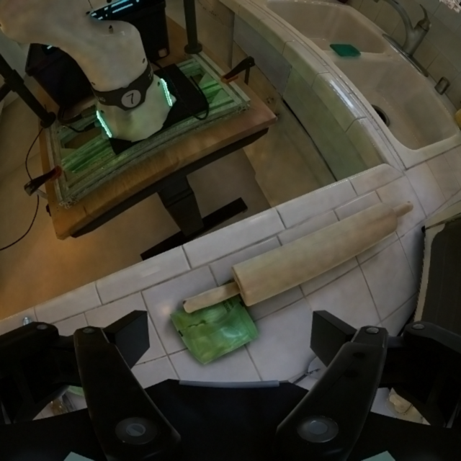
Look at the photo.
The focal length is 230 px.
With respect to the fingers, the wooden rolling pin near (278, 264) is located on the right.
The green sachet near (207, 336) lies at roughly 11 in from the camera.
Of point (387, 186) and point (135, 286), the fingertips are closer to point (135, 286).
